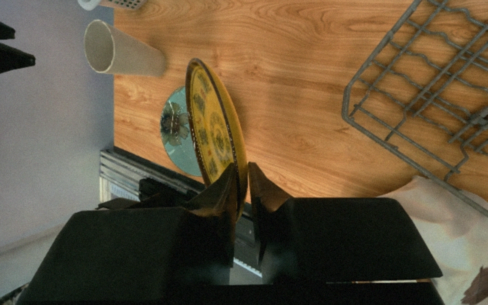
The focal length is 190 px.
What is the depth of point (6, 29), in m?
0.238
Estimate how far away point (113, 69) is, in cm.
34.4
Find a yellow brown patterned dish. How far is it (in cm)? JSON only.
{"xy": [214, 142], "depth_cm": 20.4}
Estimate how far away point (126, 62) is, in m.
0.351
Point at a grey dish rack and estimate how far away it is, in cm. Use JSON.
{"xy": [401, 21], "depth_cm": 19.4}
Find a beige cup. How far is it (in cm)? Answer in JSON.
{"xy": [110, 53], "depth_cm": 39.0}
